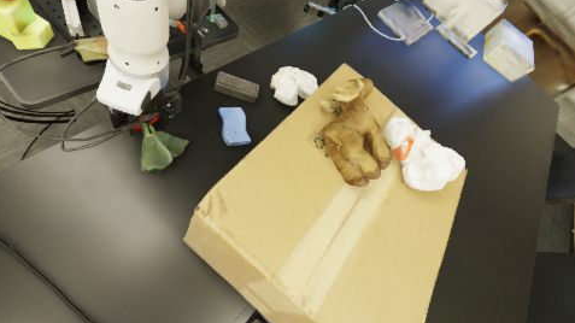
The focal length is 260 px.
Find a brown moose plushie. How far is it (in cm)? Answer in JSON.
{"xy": [358, 137], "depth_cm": 41.7}
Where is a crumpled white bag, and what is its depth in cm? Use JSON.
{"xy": [414, 146], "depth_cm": 46.2}
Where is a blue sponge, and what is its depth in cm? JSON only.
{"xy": [229, 129], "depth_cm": 68.6}
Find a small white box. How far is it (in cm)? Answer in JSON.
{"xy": [516, 62], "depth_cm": 140.1}
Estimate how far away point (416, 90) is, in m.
1.110
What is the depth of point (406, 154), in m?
0.459
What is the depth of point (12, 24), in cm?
49.9
